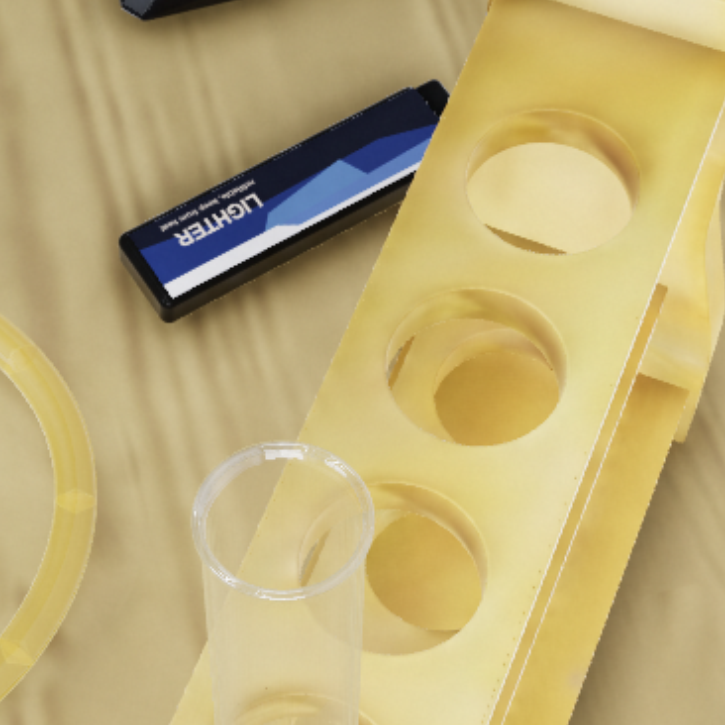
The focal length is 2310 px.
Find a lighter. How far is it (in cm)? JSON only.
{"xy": [248, 208], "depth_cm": 50.7}
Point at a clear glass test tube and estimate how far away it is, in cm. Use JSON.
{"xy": [304, 527], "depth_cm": 29.0}
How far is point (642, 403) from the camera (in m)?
0.472
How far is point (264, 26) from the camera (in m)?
0.543
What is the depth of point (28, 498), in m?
0.489
